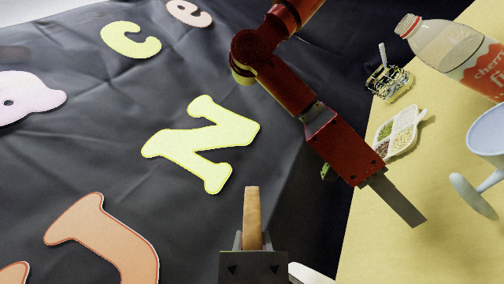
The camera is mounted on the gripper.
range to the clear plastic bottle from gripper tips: 36 cm.
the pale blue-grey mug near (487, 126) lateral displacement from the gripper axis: Right by 30 cm.
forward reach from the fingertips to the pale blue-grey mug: 7 cm.
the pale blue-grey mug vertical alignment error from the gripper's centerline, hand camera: Up by 11 cm.
